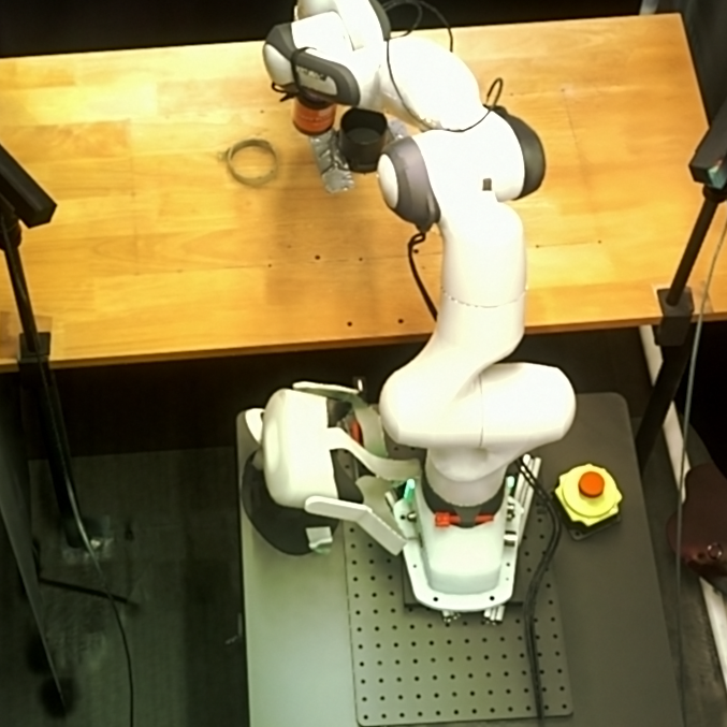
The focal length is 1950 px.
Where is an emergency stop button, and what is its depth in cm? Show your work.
Pixel: (585, 515)
Opposite edges: (571, 470), (602, 530)
Apparent size = sqrt((602 - 571)^2 + (530 - 470)^2) = 68 px
Actual size ≈ 10.2 cm
Depth = focal length * actual size / apparent size = 1950 * 10.2 / 68 = 292.5 cm
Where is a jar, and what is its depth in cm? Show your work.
Pixel: (302, 117)
Opposite edges: (291, 113), (333, 121)
Apparent size = sqrt((333 - 291)^2 + (121 - 113)^2) = 43 px
Actual size ≈ 6.9 cm
Depth = focal length * actual size / apparent size = 1950 * 6.9 / 43 = 312.9 cm
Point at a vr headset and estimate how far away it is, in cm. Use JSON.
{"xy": [294, 430], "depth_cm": 272.5}
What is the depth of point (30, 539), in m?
3.721
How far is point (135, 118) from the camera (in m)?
3.278
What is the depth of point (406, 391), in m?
2.526
